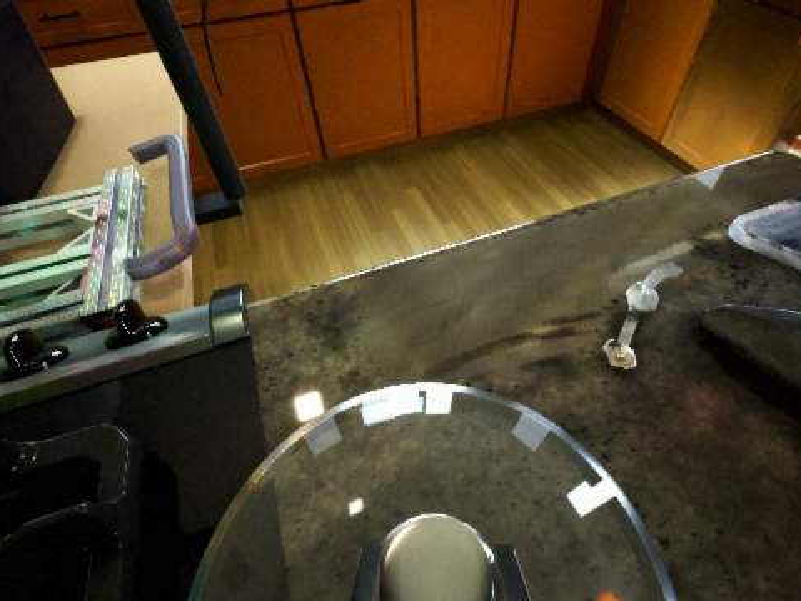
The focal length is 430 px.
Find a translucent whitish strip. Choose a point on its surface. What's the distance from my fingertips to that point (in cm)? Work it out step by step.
Where the fingertips would meet: at (436, 567), depth ≈ 14.8 cm
Translucent whitish strip: at (636, 299), depth ≈ 30.3 cm
Ahead = object depth - fingertip depth = 30.3 - 14.8 = 15.5 cm
Right of the fingertips ≈ 14.6 cm
Down from the fingertips ≈ -9.2 cm
Straight-line distance = √(ahead² + right² + down²) = √(15.5² + 14.6² + (-9.2)²) = 23.2 cm
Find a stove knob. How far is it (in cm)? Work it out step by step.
Position in the image: (127, 316)
Edge pixels: (122, 300), (139, 341)
Apparent size = √((139 - 122)² + (341 - 300)²) = 44 px
Real size ≈ 3.6 cm
Distance = focal length · real size / apparent size = 430 · 3.6 / 44 = 35.2 cm
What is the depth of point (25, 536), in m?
0.186
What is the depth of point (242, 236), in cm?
180.2
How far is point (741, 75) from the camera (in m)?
1.533
